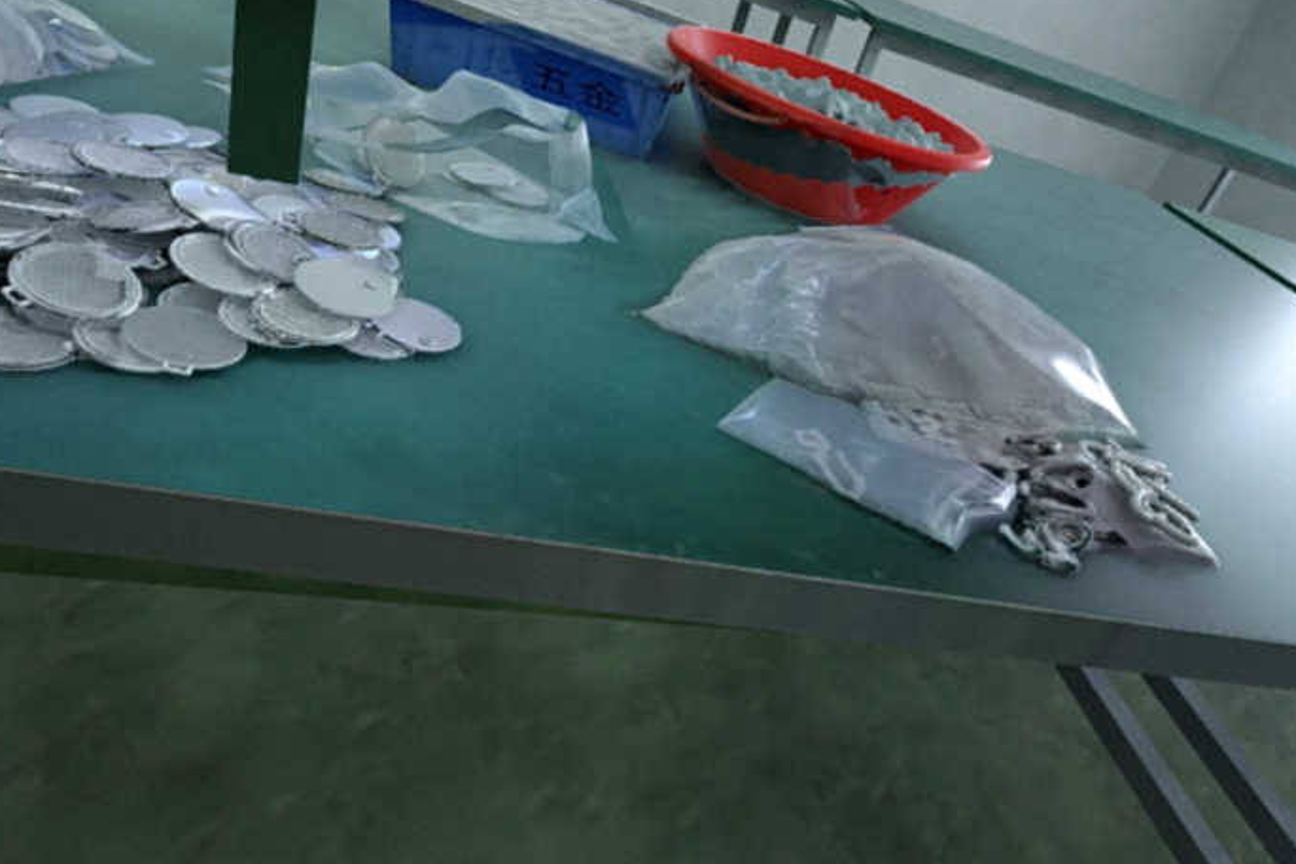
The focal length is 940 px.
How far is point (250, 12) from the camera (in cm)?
31.1
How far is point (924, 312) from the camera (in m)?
0.547
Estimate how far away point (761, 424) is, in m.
0.456
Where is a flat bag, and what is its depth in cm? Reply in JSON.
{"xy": [954, 511], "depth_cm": 42.9}
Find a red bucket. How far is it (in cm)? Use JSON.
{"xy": [770, 55], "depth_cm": 90.8}
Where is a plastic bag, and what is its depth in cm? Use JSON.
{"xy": [946, 328], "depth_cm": 54.8}
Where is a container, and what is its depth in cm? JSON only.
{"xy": [608, 23], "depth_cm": 87.0}
